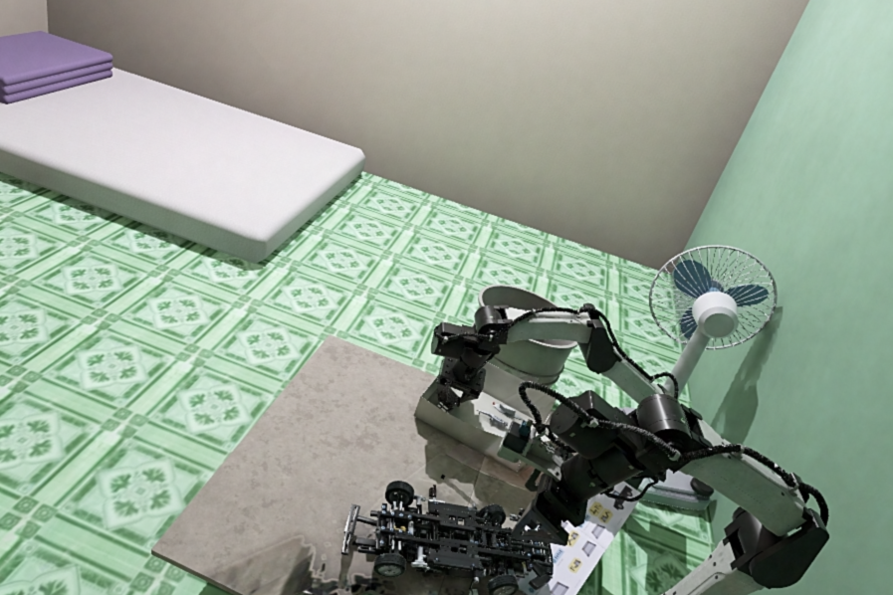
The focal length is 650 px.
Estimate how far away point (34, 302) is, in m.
1.869
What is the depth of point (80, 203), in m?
2.386
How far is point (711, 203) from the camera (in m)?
2.817
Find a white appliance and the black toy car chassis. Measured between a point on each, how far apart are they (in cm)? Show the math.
White appliance: at (713, 317), depth ≈ 171.4 cm
Black toy car chassis: at (401, 536), depth ≈ 110.5 cm
Difference across the image ≈ 87.3 cm
Depth difference = 171.4 - 110.5 = 60.9 cm
Distance = √(difference across the image² + depth difference²) = √(87.3² + 60.9²) = 106.4 cm
